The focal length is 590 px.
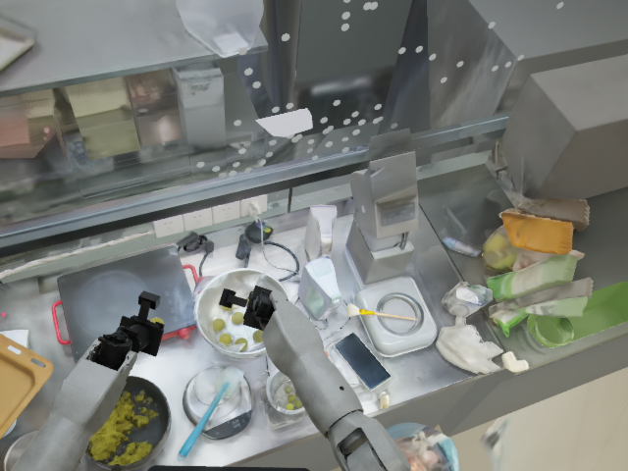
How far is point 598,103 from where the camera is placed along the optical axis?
5.796 ft

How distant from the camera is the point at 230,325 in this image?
1.632 meters

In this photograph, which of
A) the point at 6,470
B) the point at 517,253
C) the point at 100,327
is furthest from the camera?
the point at 517,253

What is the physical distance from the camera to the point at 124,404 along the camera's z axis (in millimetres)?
1513

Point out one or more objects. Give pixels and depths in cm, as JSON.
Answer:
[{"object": "grey boxy stand", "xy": [374, 222], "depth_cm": 158.7}, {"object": "kitchen scale", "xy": [221, 419], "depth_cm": 152.5}, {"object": "orange packet", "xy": [534, 245], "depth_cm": 179.2}, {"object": "black phone", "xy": [367, 363], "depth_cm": 162.4}, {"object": "green packet", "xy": [571, 311], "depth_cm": 176.6}]

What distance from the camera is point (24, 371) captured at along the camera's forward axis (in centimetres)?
142.0

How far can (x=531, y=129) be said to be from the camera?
1.873 metres

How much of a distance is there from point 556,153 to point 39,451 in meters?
1.571

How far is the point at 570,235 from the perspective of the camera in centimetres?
185.0

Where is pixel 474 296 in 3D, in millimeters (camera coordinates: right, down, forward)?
(470, 180, 1725)

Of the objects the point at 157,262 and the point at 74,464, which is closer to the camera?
the point at 74,464

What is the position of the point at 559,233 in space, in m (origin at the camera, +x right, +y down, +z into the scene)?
(0.758, -0.008, 1.815)

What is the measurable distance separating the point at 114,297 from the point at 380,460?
913 millimetres

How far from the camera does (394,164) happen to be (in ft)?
5.035

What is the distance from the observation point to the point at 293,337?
1249mm

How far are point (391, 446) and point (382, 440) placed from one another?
2.1 cm

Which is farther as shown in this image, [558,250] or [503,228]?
[503,228]

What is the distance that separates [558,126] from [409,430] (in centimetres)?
106.0
